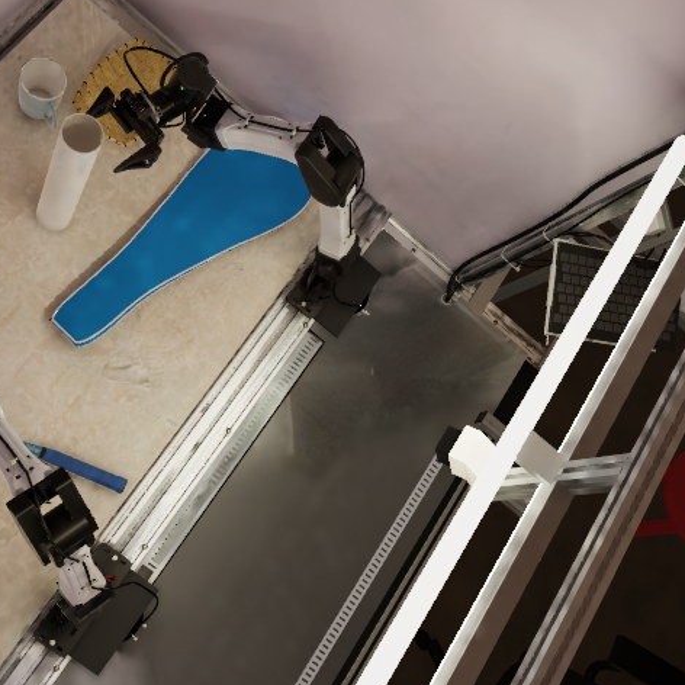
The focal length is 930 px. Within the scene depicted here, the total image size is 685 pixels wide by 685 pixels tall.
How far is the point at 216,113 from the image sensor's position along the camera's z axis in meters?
1.642

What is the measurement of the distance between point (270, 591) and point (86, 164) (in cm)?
86.9

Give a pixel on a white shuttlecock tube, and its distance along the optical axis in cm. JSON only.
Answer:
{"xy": [67, 183], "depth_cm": 153.1}

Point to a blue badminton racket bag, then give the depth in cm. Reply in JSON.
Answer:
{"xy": [195, 228], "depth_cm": 184.9}

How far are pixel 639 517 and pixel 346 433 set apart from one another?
0.989 meters

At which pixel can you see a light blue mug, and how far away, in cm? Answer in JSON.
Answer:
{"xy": [45, 79], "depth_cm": 176.6}

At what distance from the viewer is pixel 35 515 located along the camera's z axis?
1262 millimetres

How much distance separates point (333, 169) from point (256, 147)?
152mm

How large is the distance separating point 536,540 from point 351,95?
3.400ft

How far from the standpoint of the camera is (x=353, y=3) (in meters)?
1.613

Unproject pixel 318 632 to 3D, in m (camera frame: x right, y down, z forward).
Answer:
(-0.047, 0.566, 1.810)

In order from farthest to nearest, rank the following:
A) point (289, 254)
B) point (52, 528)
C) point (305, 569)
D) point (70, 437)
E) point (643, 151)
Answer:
point (289, 254) → point (305, 569) → point (70, 437) → point (643, 151) → point (52, 528)

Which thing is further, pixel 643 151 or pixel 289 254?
pixel 289 254

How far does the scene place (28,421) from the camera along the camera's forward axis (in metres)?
1.676

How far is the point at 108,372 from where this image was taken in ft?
5.743

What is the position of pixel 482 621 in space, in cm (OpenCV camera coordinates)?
(15.6, 31.1, 103.6)

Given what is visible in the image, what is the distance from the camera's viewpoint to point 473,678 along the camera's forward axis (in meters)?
1.018

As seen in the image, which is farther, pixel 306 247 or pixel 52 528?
pixel 306 247

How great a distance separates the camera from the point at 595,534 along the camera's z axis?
0.970 meters

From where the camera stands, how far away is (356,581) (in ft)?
6.107
